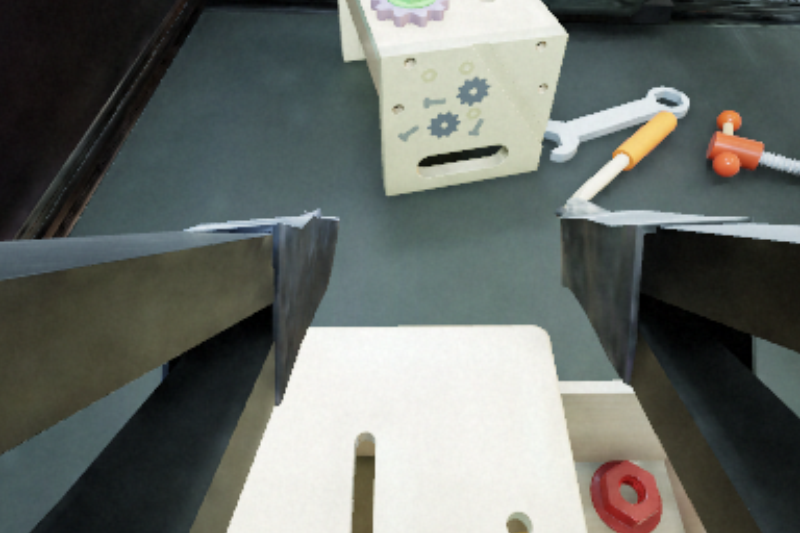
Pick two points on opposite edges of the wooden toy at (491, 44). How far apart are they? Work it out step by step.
True span: about 14.1 cm
Edges: (367, 60), (568, 35)
Apparent span = sqrt((568 - 367)^2 + (60 - 35)^2) = 203 px
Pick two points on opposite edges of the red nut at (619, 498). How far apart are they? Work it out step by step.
True span: about 3.1 cm
Edges: (592, 498), (659, 498)
Apparent span = 659 - 592 = 67 px
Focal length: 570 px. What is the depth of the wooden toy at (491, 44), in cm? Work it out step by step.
Distance = focal length * true span / apparent span = 570 * 14.1 / 203 = 39.6 cm
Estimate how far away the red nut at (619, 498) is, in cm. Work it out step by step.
Distance = focal length * true span / apparent span = 570 * 3.1 / 67 = 26.4 cm
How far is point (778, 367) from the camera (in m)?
0.352
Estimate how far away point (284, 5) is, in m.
0.652
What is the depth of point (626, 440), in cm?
27.5
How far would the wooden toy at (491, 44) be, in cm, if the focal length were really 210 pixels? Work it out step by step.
Distance = focal length * true span / apparent span = 210 * 14.1 / 203 = 14.6 cm
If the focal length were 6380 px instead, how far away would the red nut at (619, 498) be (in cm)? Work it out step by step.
Distance = focal length * true span / apparent span = 6380 * 3.1 / 67 = 295.2 cm
